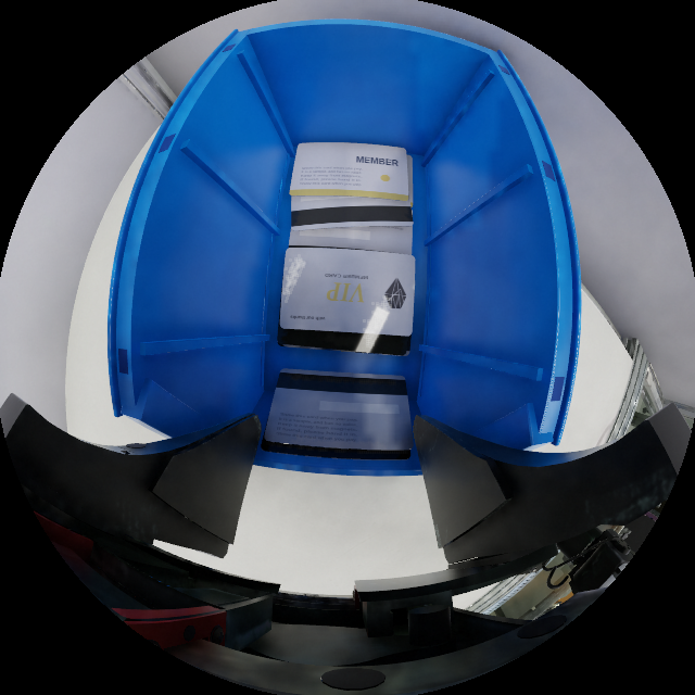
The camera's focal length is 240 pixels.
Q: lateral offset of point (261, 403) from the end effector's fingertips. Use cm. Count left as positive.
5.2

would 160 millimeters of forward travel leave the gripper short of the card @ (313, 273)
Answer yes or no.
no

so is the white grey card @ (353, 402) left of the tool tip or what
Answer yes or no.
no

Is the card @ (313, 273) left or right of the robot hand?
left

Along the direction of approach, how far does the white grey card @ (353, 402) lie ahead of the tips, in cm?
2.2

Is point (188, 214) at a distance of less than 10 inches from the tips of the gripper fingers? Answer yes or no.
yes

